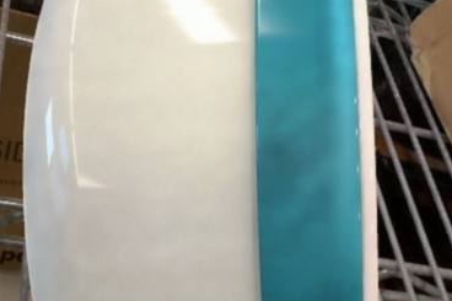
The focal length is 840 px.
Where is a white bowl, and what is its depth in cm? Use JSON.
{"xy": [140, 130], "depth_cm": 13.9}
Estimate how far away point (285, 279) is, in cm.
13.7
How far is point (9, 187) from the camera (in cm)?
109.7
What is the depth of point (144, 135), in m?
0.139
